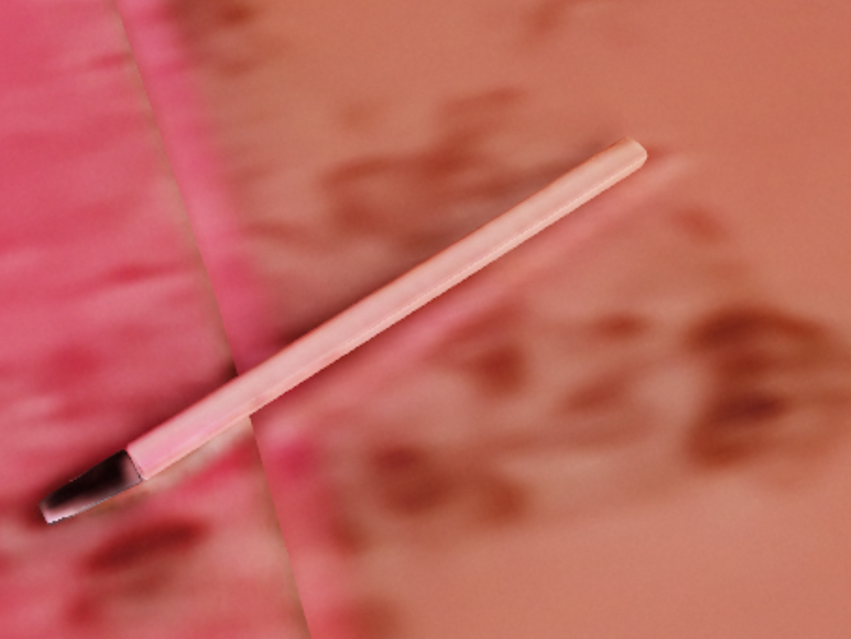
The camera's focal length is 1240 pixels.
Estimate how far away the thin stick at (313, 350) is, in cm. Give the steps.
Actual size ≈ 15.7 cm
Edges: (45, 520), (640, 144)
Size in pixels = √((640 - 45)² + (520 - 144)²) = 704 px
Distance from the camera = focal length · actual size / size in pixels = 1240 · 15.7 / 704 = 27.7 cm
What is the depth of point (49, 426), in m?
0.261
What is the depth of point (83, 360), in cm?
27.0
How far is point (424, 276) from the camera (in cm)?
26.9
